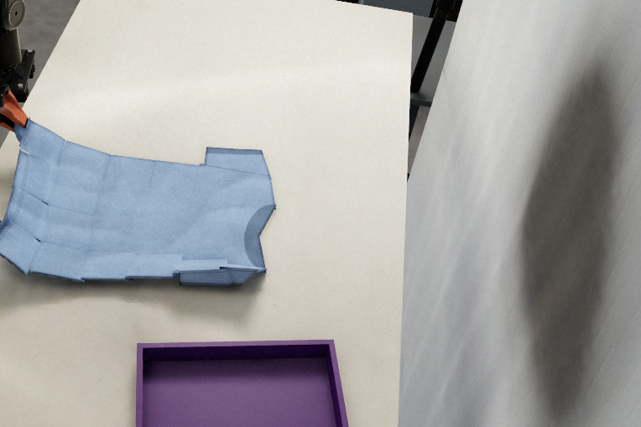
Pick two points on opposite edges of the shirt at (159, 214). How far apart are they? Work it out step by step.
Physical size: about 40.2 cm
Opposite edges: (11, 193), (263, 229)
Size in pixels = sqrt((263 - 11)^2 + (229 - 193)^2) = 255 px
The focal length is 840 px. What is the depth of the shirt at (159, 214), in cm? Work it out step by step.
Depth = focal length * physical size / size in pixels = 840 * 40.2 / 255 = 132.4 cm
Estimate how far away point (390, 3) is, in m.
2.62
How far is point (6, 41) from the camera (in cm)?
149.3
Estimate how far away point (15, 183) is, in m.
1.32
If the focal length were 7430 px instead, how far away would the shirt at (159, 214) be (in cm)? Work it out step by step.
Depth = focal length * physical size / size in pixels = 7430 * 40.2 / 255 = 1171.3 cm
